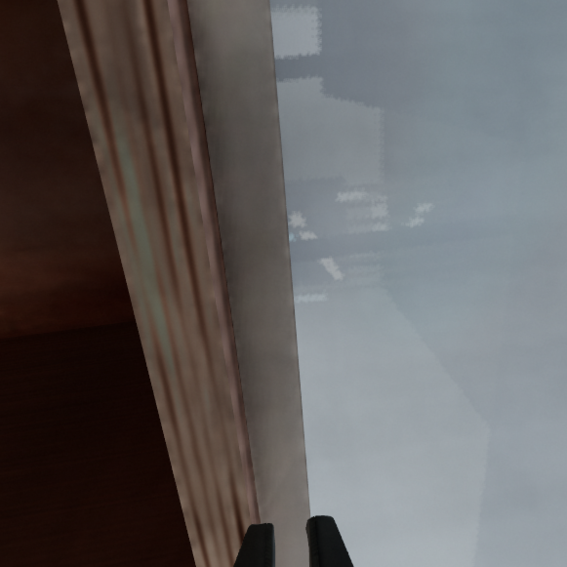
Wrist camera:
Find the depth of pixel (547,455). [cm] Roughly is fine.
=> 62 centimetres.
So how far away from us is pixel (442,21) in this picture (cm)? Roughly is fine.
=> 38 centimetres.
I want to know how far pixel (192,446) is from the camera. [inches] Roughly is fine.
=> 4 inches.
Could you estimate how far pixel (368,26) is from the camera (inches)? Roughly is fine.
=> 15 inches.
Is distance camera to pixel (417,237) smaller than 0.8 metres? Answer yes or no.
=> Yes.
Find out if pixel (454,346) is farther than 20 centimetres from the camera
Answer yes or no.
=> Yes.
